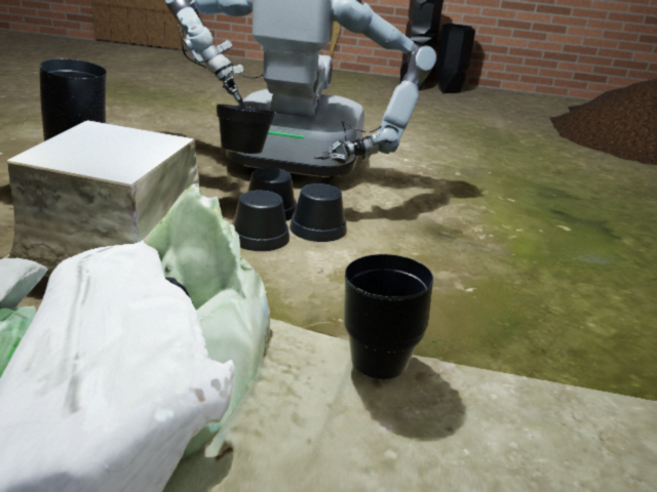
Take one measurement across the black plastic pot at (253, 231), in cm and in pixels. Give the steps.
True size: about 22.9 cm
Edges: (260, 190), (260, 251)
Apparent size = 251 - 190 = 61 px
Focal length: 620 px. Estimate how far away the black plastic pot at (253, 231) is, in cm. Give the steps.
Distance from the camera = focal length * true size / apparent size = 620 * 22.9 / 61 = 232.8 cm
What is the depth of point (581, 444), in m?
1.491
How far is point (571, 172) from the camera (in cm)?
317.9
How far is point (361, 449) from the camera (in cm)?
141.8
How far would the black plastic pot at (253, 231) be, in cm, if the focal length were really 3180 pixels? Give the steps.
Distance from the camera = focal length * true size / apparent size = 3180 * 22.9 / 61 = 1193.8 cm
